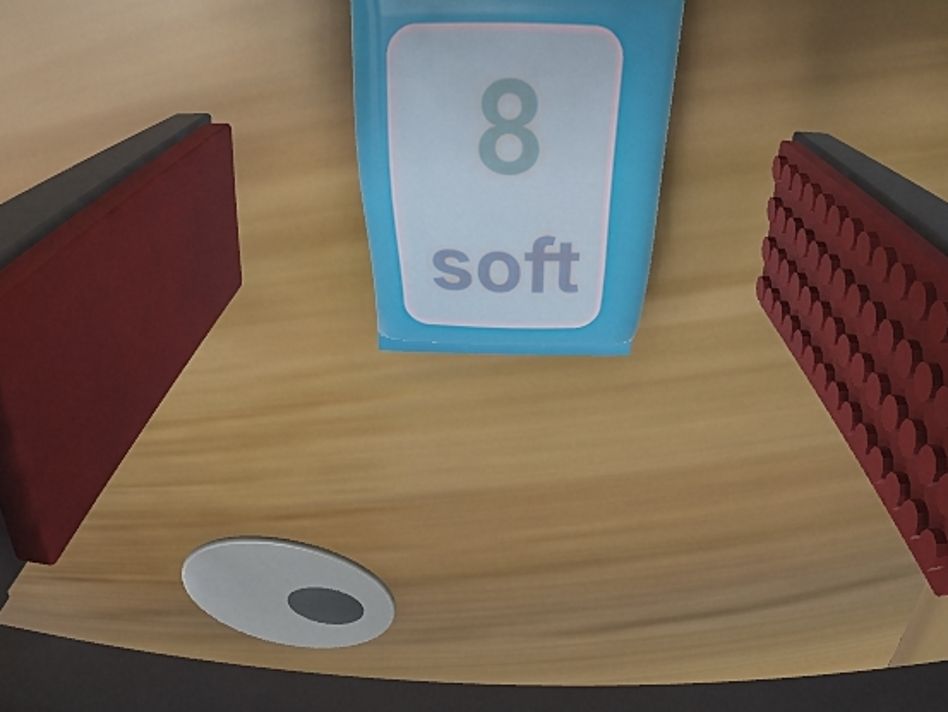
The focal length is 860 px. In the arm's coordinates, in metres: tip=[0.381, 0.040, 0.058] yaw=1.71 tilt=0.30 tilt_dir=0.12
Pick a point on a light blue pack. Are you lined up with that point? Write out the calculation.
Light blue pack: at (496, 153)
Where the gripper would land: (502, 121)
Gap right in the image ≈ -0.001 m
Gap up in the image ≈ -0.005 m
Image right, in the arm's axes = (cos(yaw), sin(yaw)) = (cos(1.71), sin(1.71)) = (-0.139, 0.990)
Image up, in the arm's axes = (-sin(yaw), cos(yaw)) = (-0.990, -0.139)
Move = gap right * image right + gap up * image up = -0.001 * (-0.139, 0.990) + (-0.005) * (-0.990, -0.139) = (0.005, 0.000) m
Goal = tip + move = (0.381, 0.040) + (0.005, 0.000) = (0.386, 0.040) m
Distance to move = sqrt(0.005^2 + 0.000^2) = 0.005 m
Lined up (within 0.02 m)? 0.005 < 0.02, so yes
